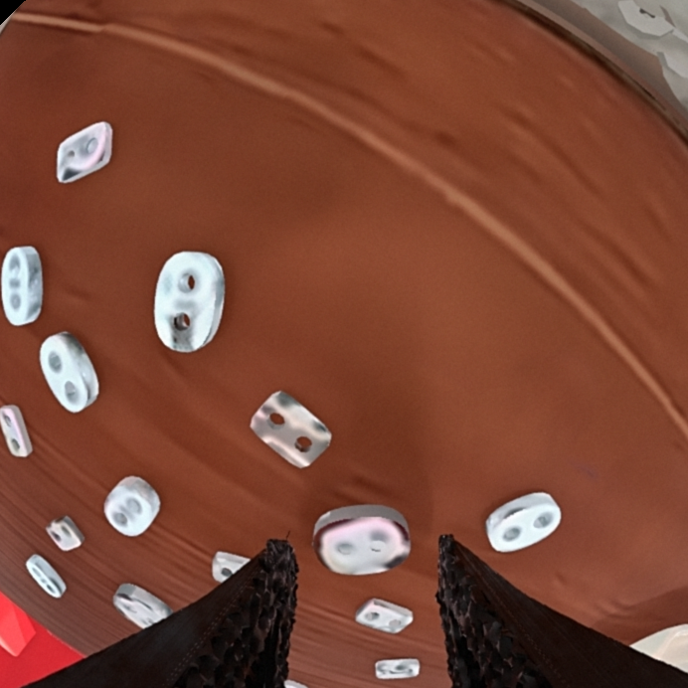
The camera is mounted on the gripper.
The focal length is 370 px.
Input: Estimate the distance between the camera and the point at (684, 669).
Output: 4.0 in
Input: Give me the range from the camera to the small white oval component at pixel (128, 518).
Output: 3.6 in
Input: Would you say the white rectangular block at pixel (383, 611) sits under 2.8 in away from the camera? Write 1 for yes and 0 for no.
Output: 0
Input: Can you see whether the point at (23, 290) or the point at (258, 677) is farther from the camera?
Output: The point at (23, 290)
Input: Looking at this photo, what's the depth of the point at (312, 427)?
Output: 3.3 in
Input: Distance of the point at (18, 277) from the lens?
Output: 3.1 in
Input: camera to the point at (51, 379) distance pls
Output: 3.3 in
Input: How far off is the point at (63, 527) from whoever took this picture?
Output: 3.9 in
